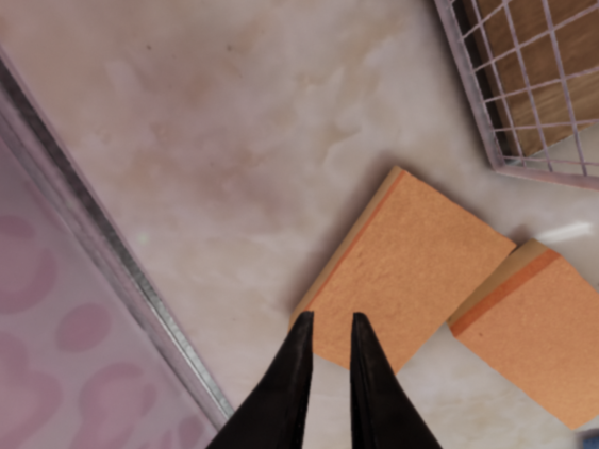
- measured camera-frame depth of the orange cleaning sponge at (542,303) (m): 0.108
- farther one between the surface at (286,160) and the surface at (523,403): surface at (523,403)
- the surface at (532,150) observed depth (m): 0.092
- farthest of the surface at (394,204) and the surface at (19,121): surface at (19,121)
